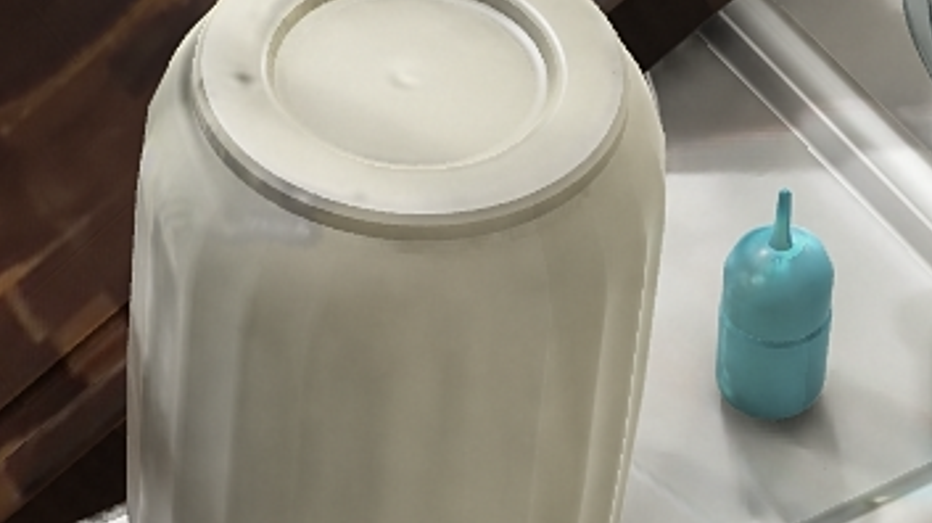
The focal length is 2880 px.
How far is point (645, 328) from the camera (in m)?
0.57
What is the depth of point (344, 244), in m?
0.51
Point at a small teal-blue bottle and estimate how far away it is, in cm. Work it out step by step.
Location: (751, 360)
Endpoints: (718, 318), (831, 325)
Apparent size = sqrt((831 - 718)^2 + (325 - 318)^2) = 113 px
Physical size ≈ 2.5 cm
Depth = focal length * physical size / apparent size = 2880 * 2.5 / 113 = 63.7 cm
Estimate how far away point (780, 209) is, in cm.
62.1
